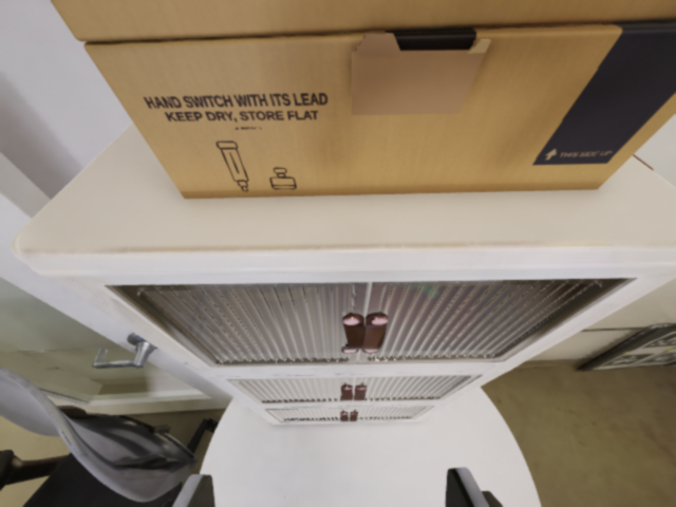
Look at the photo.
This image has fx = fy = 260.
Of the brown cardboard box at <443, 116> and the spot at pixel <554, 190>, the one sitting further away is the spot at pixel <554, 190>.
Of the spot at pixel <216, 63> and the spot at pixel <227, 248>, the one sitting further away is the spot at pixel <227, 248>.
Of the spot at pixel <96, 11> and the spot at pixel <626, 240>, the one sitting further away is the spot at pixel <626, 240>.
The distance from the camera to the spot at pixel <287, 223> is 0.176 m.
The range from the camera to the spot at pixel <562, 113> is 0.150 m.
